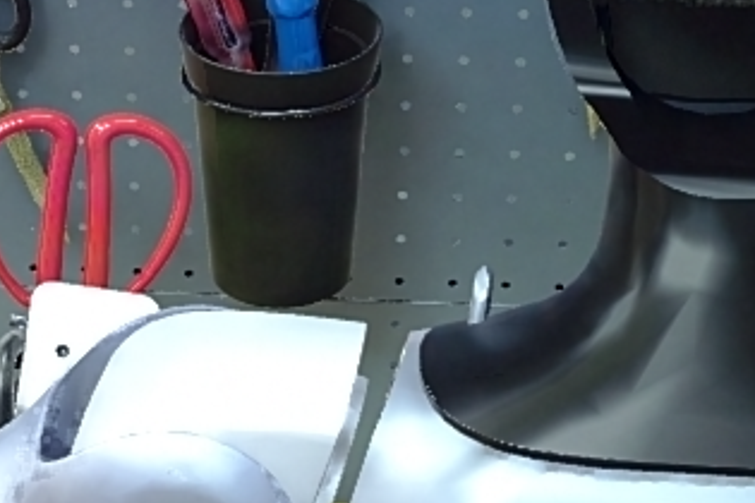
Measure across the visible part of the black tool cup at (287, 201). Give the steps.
True span ≈ 6.7 cm
Opposite edges: (203, 204), (359, 200)
Span in pixels = sqrt((359 - 203)^2 + (204 - 200)^2) = 156 px
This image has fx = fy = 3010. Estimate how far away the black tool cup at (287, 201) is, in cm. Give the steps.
Depth = focal length * true span / span in pixels = 3010 * 6.7 / 156 = 129.3 cm
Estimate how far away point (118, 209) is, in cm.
141.8
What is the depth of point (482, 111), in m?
1.360
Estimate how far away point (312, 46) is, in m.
1.264
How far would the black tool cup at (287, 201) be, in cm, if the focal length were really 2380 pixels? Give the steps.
Depth = focal length * true span / span in pixels = 2380 * 6.7 / 156 = 102.2 cm
